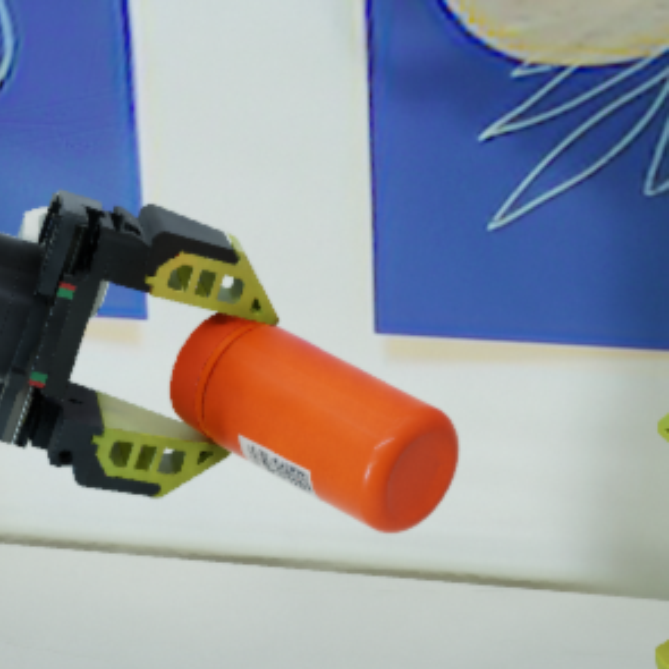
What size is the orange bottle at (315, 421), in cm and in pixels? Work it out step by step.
Real span ≈ 10.2 cm
Edge pixels: (214, 369), (446, 490)
Span in pixels = √((446 - 214)² + (490 - 369)²) = 262 px
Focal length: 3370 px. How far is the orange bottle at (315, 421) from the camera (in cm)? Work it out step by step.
Depth = focal length × real span / span in pixels = 3370 × 10.2 / 262 = 131.2 cm
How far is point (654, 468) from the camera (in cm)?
171.7
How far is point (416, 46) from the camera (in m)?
1.685
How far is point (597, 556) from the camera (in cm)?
174.6
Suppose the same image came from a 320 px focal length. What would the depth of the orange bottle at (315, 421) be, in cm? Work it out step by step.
Depth = focal length × real span / span in pixels = 320 × 10.2 / 262 = 12.5 cm
